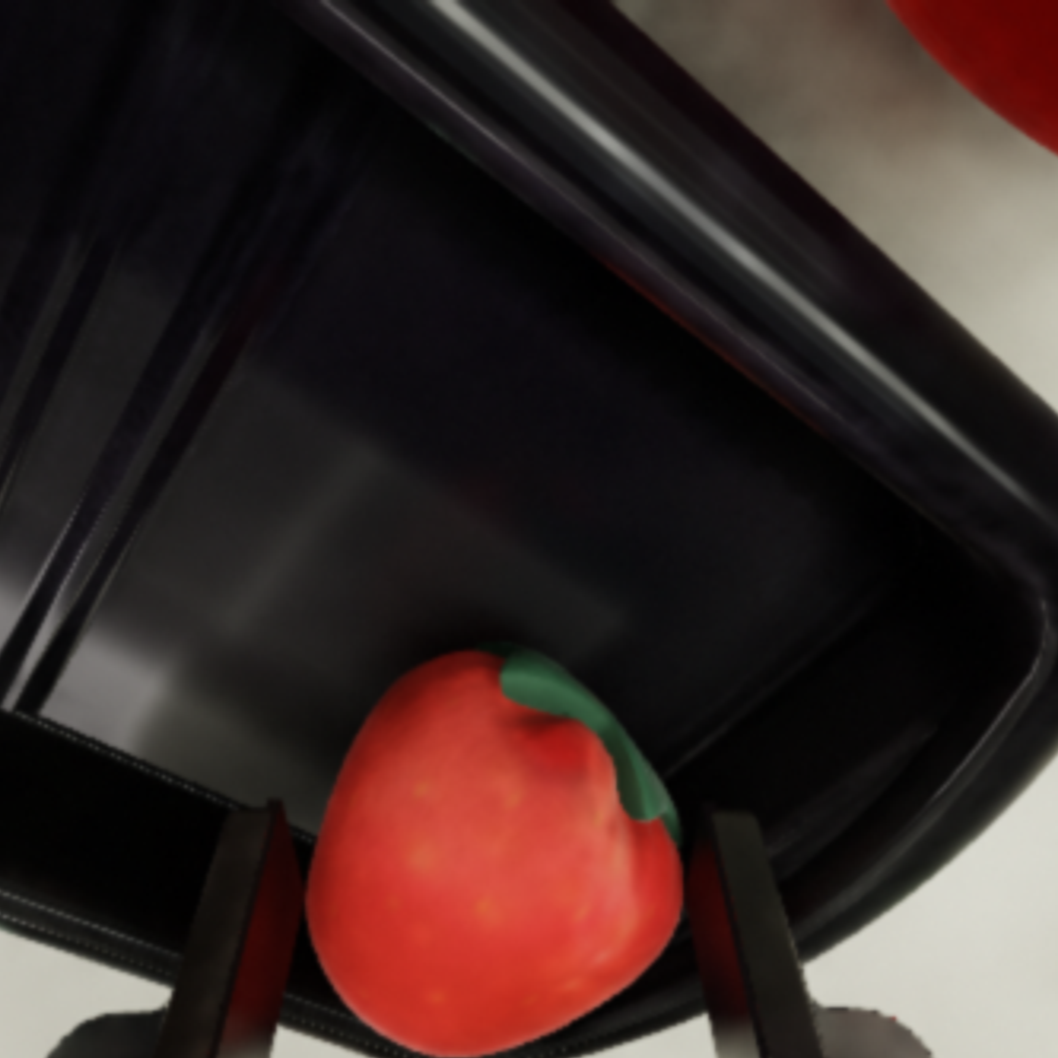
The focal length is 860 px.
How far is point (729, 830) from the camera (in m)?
0.111
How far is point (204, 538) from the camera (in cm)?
12.8
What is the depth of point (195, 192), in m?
0.100
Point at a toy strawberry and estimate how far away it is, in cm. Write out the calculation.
Position in the image: (462, 922)
Opposite edges: (321, 959), (635, 750)
Size in the image = √((635 - 321)² + (959 - 750)²) = 377 px
True size ≈ 4.8 cm
Depth = focal length × true size / size in the image = 860 × 4.8 / 377 = 10.9 cm
